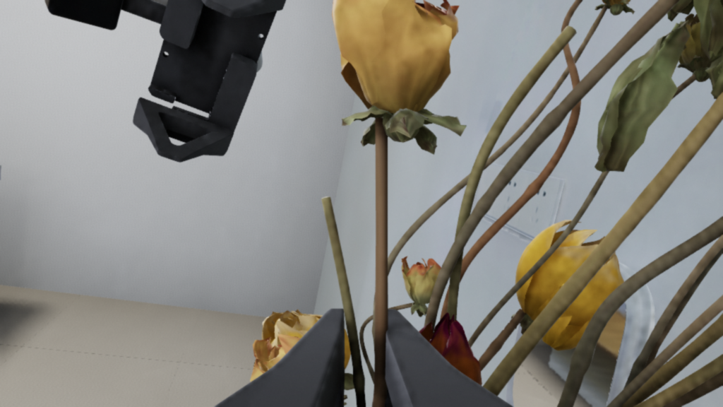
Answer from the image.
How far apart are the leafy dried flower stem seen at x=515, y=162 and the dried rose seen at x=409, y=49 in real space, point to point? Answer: about 56 mm
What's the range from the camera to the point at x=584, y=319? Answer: about 172 mm
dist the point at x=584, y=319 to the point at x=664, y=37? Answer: about 99 mm
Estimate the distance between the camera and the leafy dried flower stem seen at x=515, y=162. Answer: about 109 mm
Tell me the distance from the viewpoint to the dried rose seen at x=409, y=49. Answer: about 62 mm
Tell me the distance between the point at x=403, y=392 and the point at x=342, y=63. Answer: about 46 mm
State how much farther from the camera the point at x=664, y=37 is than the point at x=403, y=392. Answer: about 48 mm
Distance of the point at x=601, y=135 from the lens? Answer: about 117 mm
